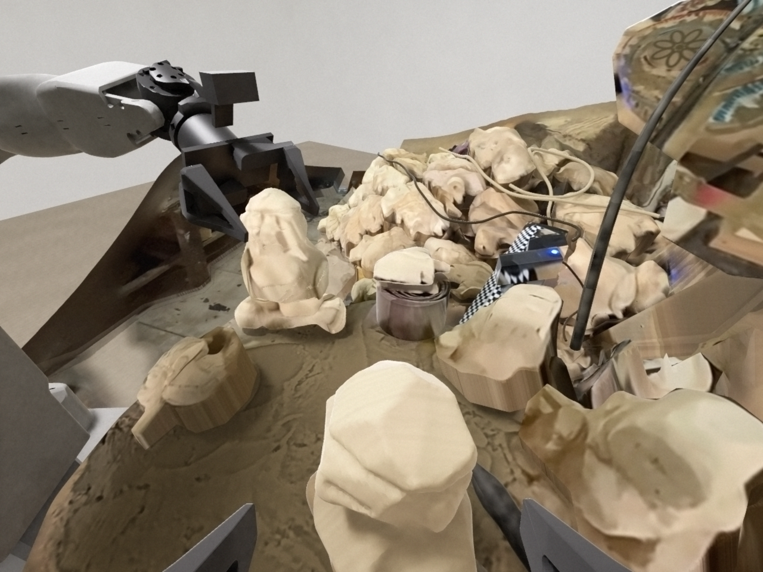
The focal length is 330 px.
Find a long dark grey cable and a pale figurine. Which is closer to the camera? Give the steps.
Long dark grey cable: pixel (642, 137), depth ≈ 23.1 cm
Pale figurine: pixel (413, 472), depth ≈ 12.2 cm
Comparison: 12.2 < 23.1
Closer to the camera: pale figurine
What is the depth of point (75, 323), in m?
1.222
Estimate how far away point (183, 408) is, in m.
0.286
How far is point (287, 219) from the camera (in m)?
0.341
